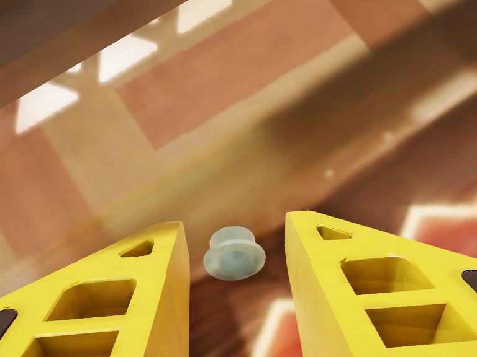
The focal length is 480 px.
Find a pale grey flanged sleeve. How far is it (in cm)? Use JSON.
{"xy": [221, 258], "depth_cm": 10.5}
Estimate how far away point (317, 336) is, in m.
0.075
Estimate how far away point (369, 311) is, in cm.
6.3
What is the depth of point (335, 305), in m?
0.063
